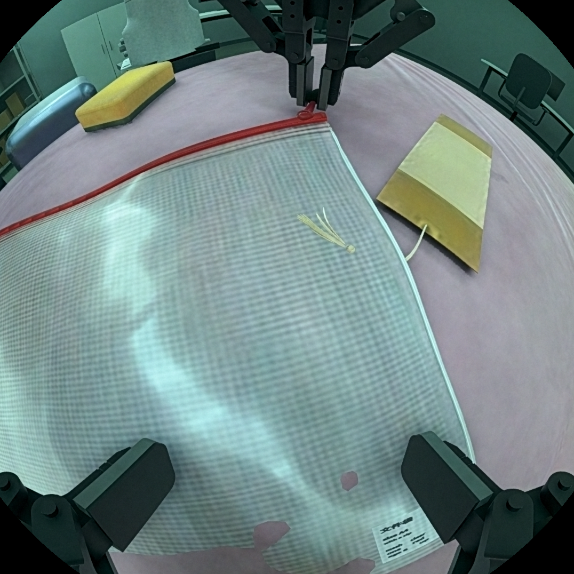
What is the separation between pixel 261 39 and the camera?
9.7 cm

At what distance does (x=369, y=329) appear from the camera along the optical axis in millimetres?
92

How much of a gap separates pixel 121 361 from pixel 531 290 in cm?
23.0

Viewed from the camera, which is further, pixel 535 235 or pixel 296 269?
pixel 535 235

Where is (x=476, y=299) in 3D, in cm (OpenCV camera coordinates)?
(9.9, 0.7, 10.3)

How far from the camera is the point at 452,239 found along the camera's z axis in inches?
4.32

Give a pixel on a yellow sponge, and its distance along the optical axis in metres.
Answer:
(120,100), 0.139 metres

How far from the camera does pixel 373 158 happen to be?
0.141 m

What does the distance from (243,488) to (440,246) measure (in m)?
0.145

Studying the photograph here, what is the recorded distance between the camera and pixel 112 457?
5.0 centimetres

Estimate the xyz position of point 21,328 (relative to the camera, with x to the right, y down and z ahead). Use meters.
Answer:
(-0.147, 0.025, 0.078)

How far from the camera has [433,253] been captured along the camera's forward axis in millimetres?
112

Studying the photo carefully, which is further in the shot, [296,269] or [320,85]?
[320,85]

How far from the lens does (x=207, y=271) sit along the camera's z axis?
0.099m

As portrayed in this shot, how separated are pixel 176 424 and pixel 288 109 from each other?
21.9 centimetres

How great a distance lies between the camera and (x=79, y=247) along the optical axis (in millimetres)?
98

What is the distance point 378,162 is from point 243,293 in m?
0.121
